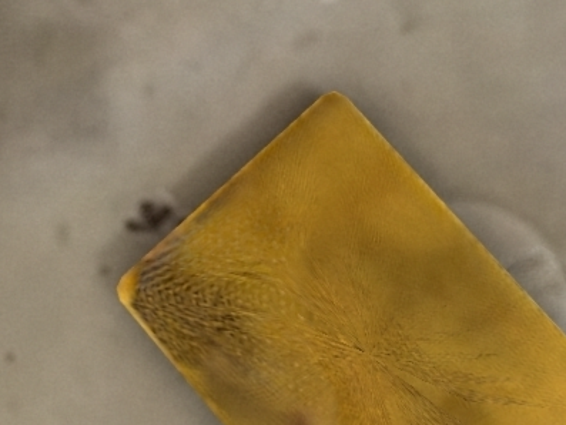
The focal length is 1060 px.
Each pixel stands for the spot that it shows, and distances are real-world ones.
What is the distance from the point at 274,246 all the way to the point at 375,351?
3.4 centimetres

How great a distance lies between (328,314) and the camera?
245 millimetres

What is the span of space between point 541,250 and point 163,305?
0.10m

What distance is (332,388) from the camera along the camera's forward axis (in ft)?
0.80

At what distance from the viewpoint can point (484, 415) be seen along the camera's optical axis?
0.773 ft

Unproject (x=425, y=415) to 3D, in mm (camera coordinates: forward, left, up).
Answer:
(238, -32, -46)

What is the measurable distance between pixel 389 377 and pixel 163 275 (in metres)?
0.06

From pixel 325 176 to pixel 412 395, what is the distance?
0.05m

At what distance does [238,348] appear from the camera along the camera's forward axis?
0.812 feet

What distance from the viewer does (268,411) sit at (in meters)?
0.24

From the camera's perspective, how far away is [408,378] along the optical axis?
0.24 meters

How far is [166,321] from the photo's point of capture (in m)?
0.25

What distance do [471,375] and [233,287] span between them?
5.8cm

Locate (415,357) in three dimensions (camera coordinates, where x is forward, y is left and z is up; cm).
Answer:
(24.0, -3.0, -3.3)

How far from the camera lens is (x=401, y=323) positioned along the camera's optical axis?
24.1 cm

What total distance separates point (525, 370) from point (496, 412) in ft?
0.04

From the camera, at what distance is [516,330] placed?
0.24m

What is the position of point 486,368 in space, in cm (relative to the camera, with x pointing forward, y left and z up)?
(23.7, -4.6, -3.5)
